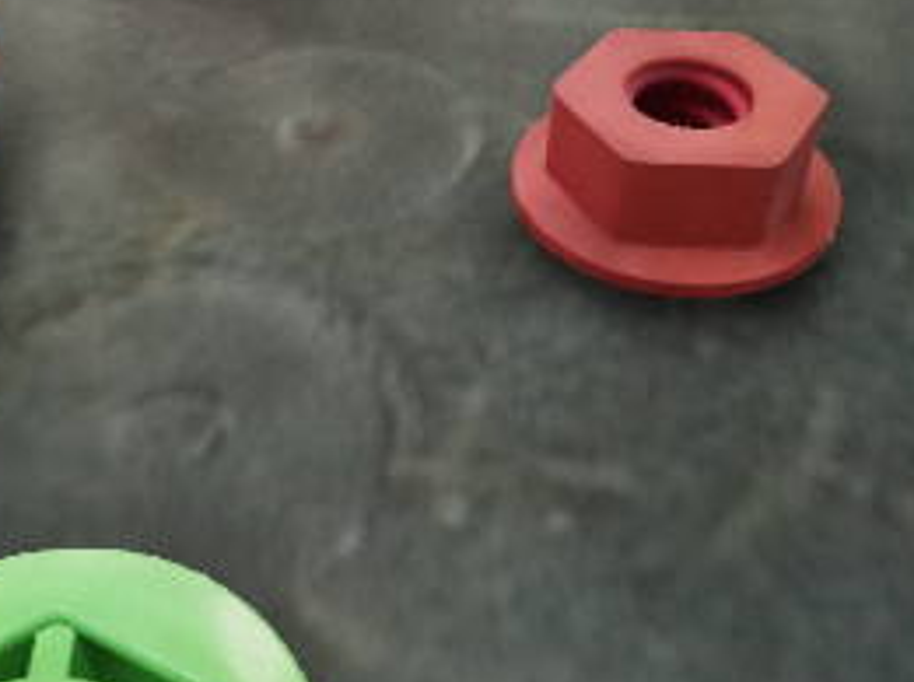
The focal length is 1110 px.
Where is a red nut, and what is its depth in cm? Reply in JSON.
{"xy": [698, 215], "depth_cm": 10.3}
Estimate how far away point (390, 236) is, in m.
0.113
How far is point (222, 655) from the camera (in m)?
0.065
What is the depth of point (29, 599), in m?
0.068
